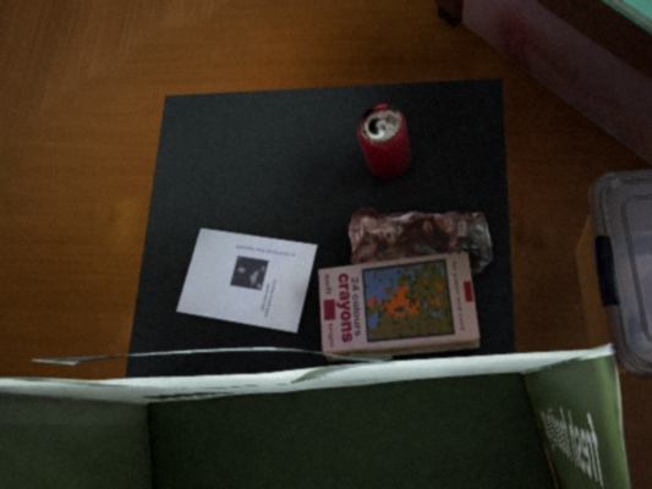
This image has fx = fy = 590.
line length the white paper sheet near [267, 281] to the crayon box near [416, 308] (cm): 22.6
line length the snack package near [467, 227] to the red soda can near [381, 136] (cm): 16.8
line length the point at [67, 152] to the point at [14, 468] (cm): 118.7
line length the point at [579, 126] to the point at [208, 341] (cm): 99.2
